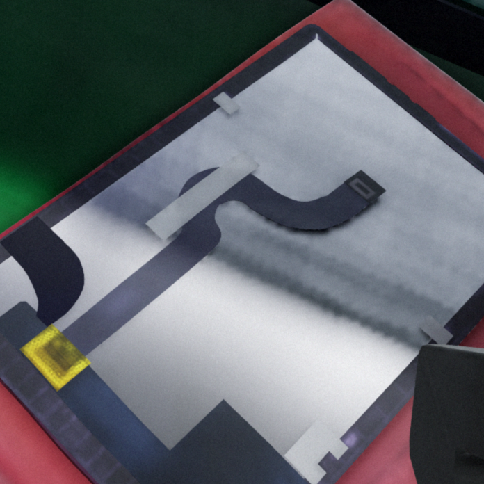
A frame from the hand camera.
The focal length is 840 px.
The point at column 273, row 25: how do the jaws need to move on all three axes to get there in metres? Right by 0.050 m, up by 0.026 m and forward by 0.353 m
hmm, the point at column 77, row 329... left of my hand or right? Left
What is the depth value of the point at column 77, row 329 in metres? About 0.314 m
gripper to the point at column 144, row 151: go left or go right? Left
What is the distance between the camera and the display panel located at column 160, row 270 in metres? About 0.332 m
